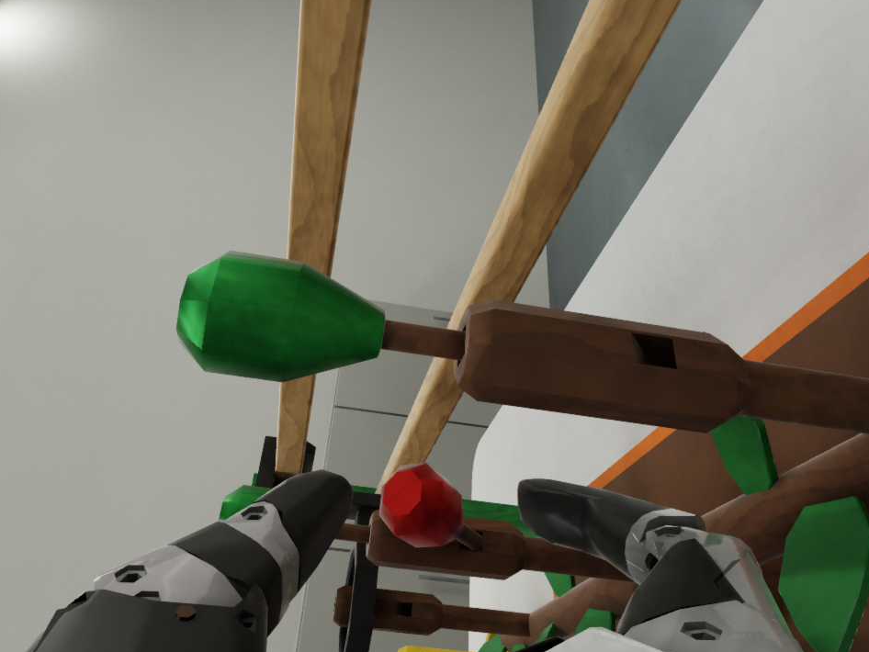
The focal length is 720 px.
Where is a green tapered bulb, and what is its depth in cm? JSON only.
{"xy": [293, 313], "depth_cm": 8.8}
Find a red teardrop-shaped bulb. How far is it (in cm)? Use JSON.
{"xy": [424, 522], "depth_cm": 14.9}
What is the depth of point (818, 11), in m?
0.28
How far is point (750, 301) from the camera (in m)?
0.30
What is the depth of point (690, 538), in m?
0.10
